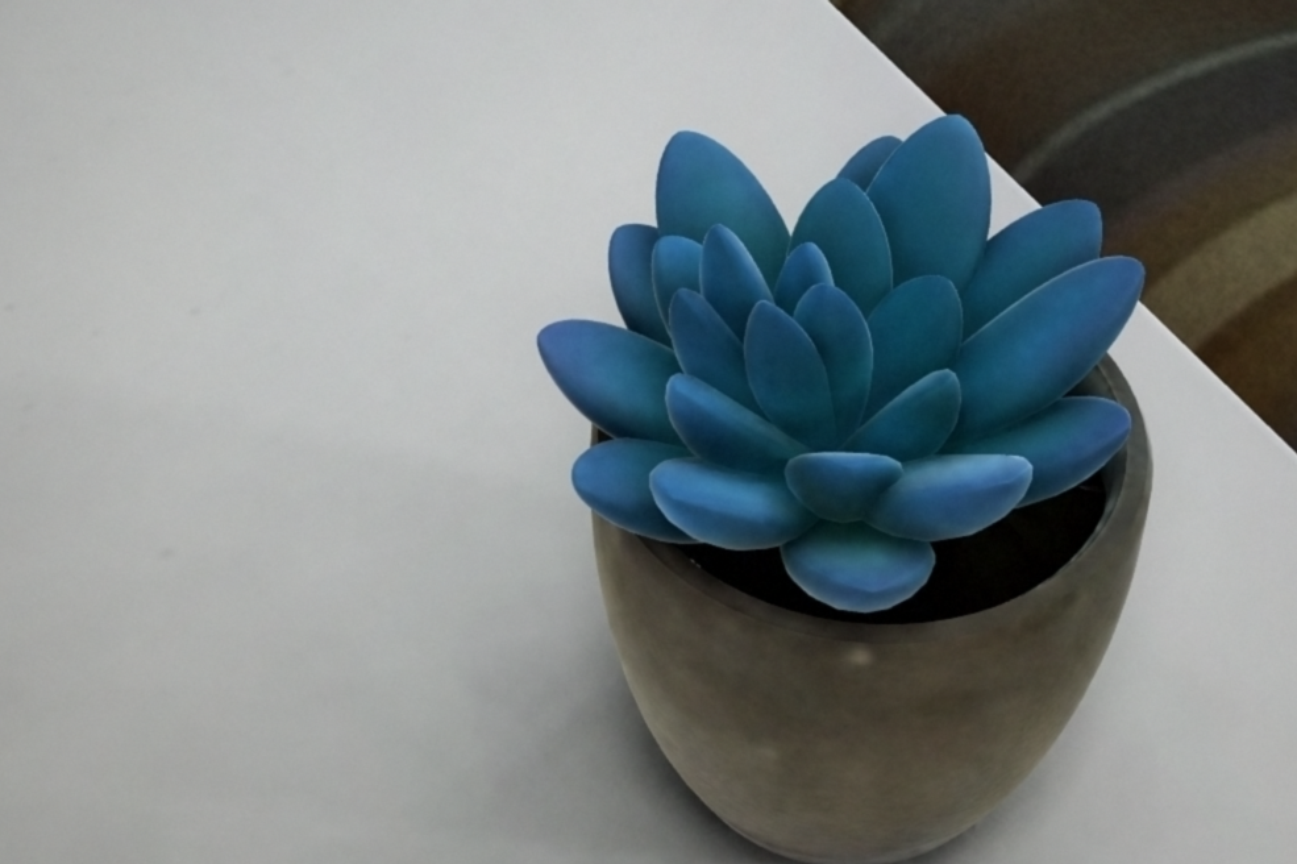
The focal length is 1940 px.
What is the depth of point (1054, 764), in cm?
24.1
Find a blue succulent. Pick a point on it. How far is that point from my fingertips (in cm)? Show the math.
Where the fingertips would meet: pixel (659, 629), depth ≈ 12.6 cm
Blue succulent: pixel (910, 414), depth ≈ 18.8 cm
Ahead = object depth - fingertip depth = 18.8 - 12.6 = 6.2 cm
Right of the fingertips ≈ 2.3 cm
Down from the fingertips ≈ -1.6 cm
Total distance = √(ahead² + right² + down²) = √(6.2² + 2.3² + (-1.6)²) = 6.8 cm
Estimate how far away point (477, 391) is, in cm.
28.6
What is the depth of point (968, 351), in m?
0.199
